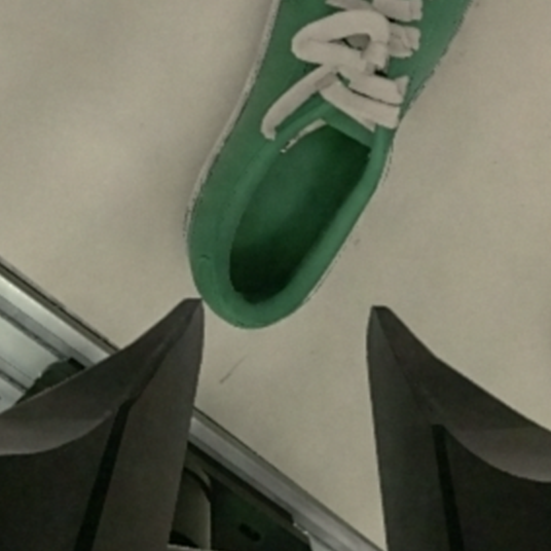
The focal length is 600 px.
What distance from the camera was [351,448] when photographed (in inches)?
15.73

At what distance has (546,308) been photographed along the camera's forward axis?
389 millimetres

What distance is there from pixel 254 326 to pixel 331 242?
54 millimetres

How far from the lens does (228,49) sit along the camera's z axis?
32.3cm

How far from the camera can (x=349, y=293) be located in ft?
1.215

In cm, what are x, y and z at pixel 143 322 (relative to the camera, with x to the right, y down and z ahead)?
(-7.8, 2.6, 36.0)

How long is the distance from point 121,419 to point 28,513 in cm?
2.5

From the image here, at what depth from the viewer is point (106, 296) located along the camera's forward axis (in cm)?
35.4

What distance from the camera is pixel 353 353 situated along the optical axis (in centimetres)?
38.2

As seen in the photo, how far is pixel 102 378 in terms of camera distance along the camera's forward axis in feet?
0.320

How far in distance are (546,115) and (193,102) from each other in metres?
0.212

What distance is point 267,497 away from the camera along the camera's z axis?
40.9 cm

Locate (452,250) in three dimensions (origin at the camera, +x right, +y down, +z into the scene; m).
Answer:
(0.110, -0.017, 0.371)

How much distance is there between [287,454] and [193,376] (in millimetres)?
269

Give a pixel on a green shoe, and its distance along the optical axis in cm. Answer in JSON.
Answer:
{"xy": [312, 45], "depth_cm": 22.9}
